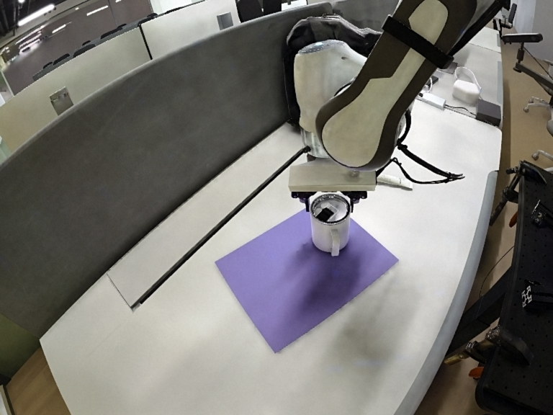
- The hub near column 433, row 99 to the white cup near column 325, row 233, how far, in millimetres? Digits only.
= 882
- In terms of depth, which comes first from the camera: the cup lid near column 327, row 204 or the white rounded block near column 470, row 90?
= cup lid
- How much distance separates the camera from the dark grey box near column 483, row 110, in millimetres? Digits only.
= 882
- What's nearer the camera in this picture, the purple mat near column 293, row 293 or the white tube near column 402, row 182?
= purple mat
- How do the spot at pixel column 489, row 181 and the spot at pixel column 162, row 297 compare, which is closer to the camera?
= spot at pixel column 162, row 297
